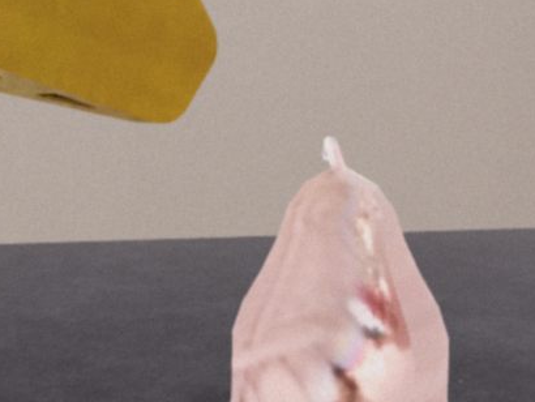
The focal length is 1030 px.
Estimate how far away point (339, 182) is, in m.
0.205
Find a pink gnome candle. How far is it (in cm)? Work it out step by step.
Location: (364, 368)
Edge pixels: (232, 366), (447, 366)
Apparent size = 447 − 232 = 215 px
Physical size ≈ 4.4 cm
Distance = focal length × physical size ÷ apparent size = 1030 × 4.4 ÷ 215 = 21.1 cm
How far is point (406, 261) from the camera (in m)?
0.209
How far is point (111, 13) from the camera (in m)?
0.126
